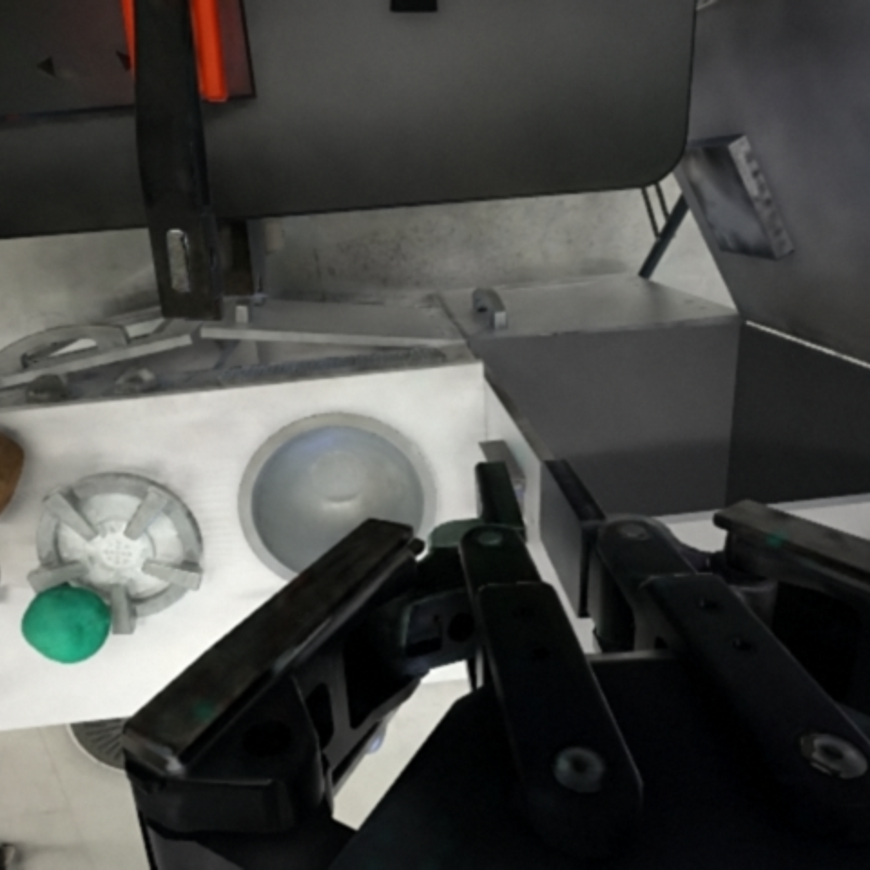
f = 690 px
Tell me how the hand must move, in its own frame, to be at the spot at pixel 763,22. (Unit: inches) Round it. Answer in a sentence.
For the jaws to reach the spot at pixel 763,22, they need to travel 7 in right, 6 in up and 10 in forward.
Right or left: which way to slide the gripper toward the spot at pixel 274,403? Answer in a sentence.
The lateral correction needed for the spot at pixel 274,403 is to the left.
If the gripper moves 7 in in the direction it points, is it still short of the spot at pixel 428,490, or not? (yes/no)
yes
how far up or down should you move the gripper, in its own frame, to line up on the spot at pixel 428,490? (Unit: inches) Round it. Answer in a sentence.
The gripper's vertical error to the spot at pixel 428,490, expressed in its own frame, is 6 in down.
